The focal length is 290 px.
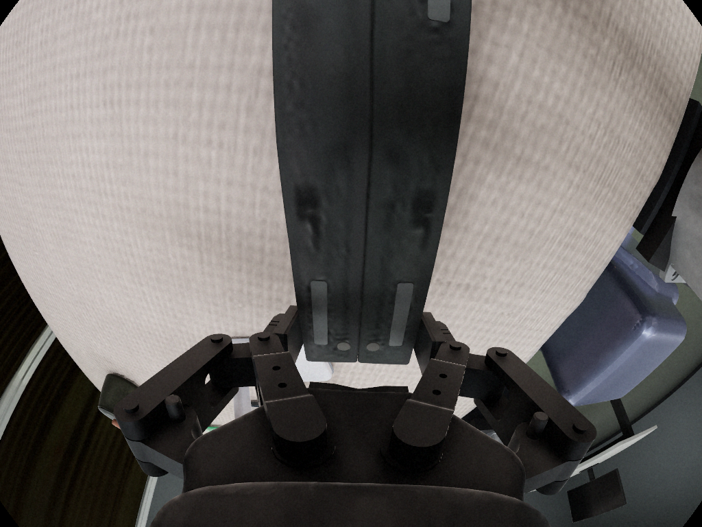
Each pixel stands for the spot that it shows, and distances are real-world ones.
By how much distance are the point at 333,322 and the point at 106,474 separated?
1.100m

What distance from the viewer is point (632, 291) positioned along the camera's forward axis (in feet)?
0.847

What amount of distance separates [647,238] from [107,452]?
1.325 m

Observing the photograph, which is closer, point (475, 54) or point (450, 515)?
point (450, 515)

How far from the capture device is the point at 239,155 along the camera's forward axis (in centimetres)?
15.2

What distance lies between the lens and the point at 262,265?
0.661 feet

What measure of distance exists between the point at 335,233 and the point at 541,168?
0.137m

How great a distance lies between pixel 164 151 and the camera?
148 mm

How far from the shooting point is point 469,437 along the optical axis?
0.199 feet

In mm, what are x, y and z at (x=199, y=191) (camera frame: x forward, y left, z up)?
(166, 97, 46)

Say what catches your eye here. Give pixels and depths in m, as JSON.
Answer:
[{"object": "dark grey folded stand", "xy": [402, 91], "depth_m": 0.078}]

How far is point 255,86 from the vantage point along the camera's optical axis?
12.8 cm

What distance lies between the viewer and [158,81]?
12.0 centimetres

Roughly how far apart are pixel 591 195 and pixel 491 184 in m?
0.086

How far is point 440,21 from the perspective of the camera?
0.063 m

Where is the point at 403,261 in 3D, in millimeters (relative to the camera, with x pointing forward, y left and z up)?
(117, -21, 1)

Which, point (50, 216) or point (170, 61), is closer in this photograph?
point (170, 61)

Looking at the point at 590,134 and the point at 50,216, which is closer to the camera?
the point at 590,134
